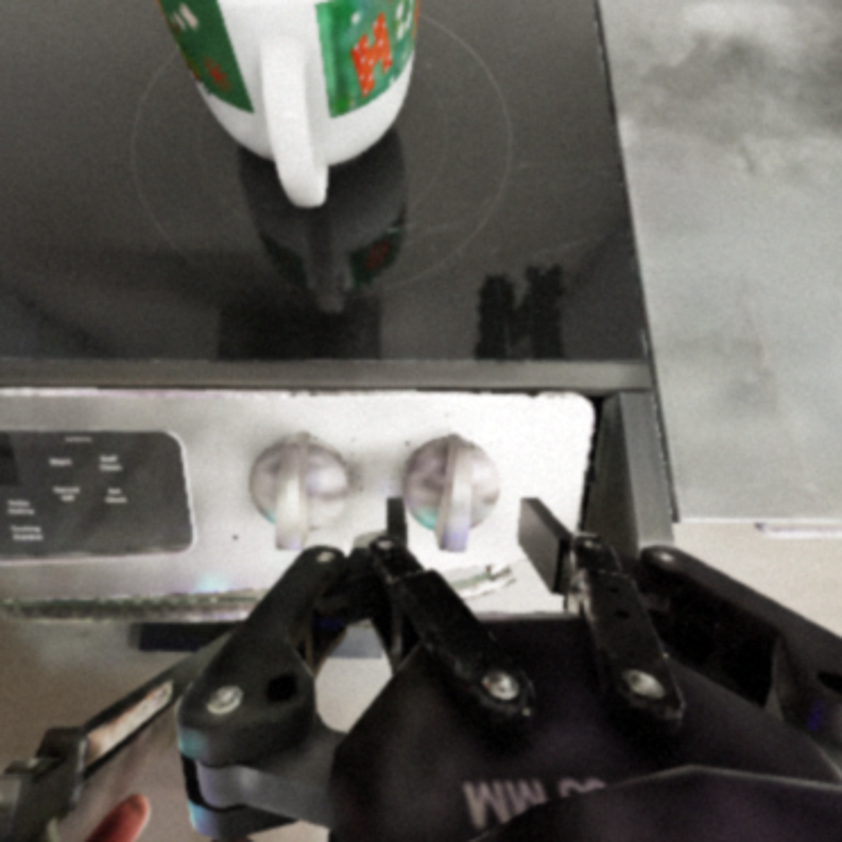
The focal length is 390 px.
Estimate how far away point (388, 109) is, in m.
0.200
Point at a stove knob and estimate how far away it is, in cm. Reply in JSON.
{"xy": [299, 499], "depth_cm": 17.8}
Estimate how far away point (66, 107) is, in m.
0.242
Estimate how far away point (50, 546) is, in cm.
22.9
